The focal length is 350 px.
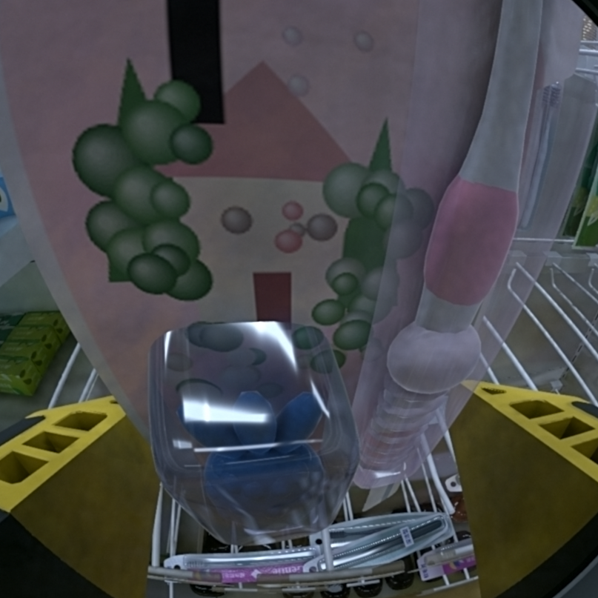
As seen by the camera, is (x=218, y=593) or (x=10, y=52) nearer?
(x=10, y=52)

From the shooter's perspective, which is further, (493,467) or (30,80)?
(493,467)

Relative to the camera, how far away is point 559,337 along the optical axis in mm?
556

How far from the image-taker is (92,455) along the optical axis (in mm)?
56

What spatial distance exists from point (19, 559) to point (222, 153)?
66mm

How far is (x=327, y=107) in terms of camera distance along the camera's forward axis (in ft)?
0.118

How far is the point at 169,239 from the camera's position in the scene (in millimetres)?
42

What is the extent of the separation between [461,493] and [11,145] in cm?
131.9

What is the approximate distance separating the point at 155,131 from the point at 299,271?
28 mm

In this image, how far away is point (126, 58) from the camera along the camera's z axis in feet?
0.088

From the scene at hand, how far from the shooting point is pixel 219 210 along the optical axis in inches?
1.64

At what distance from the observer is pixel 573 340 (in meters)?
0.567

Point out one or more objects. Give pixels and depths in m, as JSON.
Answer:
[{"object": "yellow toothpaste carton", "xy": [2, 370], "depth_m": 0.344}]

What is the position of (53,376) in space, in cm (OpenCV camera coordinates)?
(-34.3, 10.8, 39.6)

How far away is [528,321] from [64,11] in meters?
0.663

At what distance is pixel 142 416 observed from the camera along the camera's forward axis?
0.213ft

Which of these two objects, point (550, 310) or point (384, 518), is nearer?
point (384, 518)

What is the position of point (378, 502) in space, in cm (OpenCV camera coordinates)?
(10.2, 26.2, 39.0)
